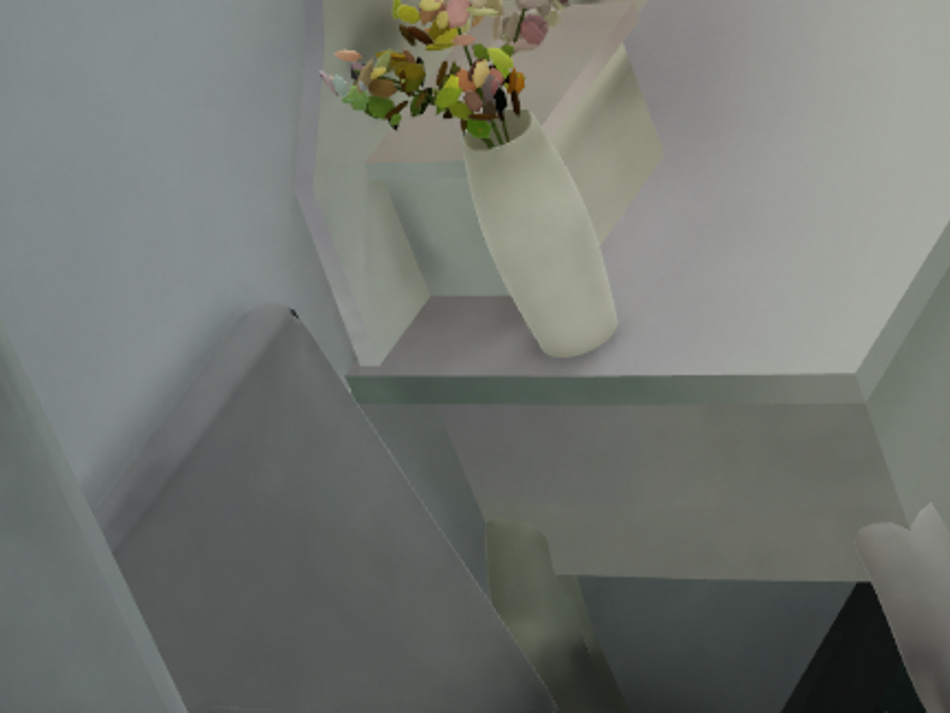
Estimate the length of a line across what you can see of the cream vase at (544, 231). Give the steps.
Actual span ≈ 7.9 cm
Edge pixels: (491, 254), (587, 213)
Apparent span = √((587 − 491)² + (254 − 213)²) = 104 px
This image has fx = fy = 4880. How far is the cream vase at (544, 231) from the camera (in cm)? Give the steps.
Depth = focal length × actual span ÷ apparent span = 4880 × 7.9 ÷ 104 = 370.7 cm
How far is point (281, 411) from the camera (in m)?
3.608
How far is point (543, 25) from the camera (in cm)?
362.8
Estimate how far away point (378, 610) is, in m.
3.656
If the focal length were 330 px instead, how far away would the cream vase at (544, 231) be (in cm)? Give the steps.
Depth = focal length × actual span ÷ apparent span = 330 × 7.9 ÷ 104 = 25.1 cm
